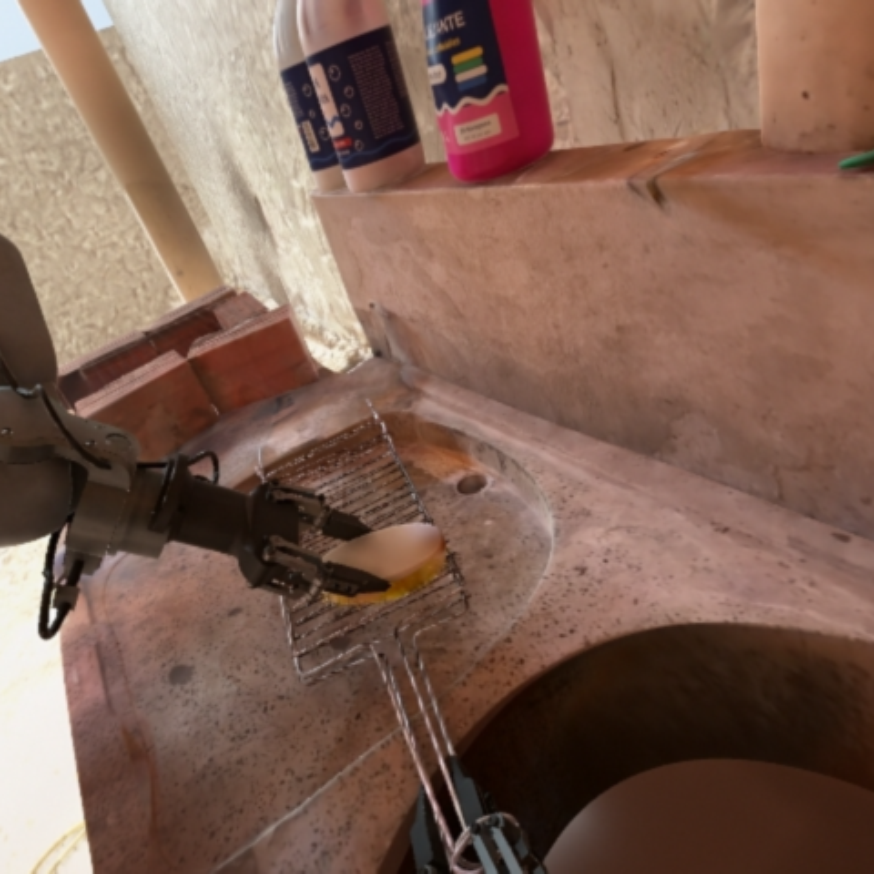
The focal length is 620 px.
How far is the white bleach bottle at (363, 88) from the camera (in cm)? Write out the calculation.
Actual size ~ 10.1 cm
Endpoints: (318, 100), (404, 78)
Size in the image = sqrt((404 - 318)**2 + (100 - 78)**2) = 89 px
Distance from the camera = focal length * actual size / size in the image = 620 * 10.1 / 89 = 70.4 cm
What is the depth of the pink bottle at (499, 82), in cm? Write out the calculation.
Actual size ~ 10.1 cm
Endpoints: (433, 94), (544, 75)
Size in the image = sqrt((544 - 433)**2 + (94 - 75)**2) = 113 px
Distance from the camera = focal length * actual size / size in the image = 620 * 10.1 / 113 = 55.4 cm
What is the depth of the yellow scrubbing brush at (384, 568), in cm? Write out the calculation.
Actual size ~ 6.0 cm
Endpoints: (373, 532), (393, 598)
Size in the image = sqrt((393 - 373)**2 + (598 - 532)**2) = 69 px
Distance from the camera = focal length * actual size / size in the image = 620 * 6.0 / 69 = 53.9 cm
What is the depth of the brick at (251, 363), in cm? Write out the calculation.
Actual size ~ 13.4 cm
Endpoints: (236, 324), (265, 398)
Size in the image = sqrt((265 - 236)**2 + (398 - 324)**2) = 79 px
Distance from the camera = focal length * actual size / size in the image = 620 * 13.4 / 79 = 105.2 cm
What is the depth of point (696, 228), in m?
0.425
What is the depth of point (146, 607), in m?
0.689
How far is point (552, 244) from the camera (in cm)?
55.2
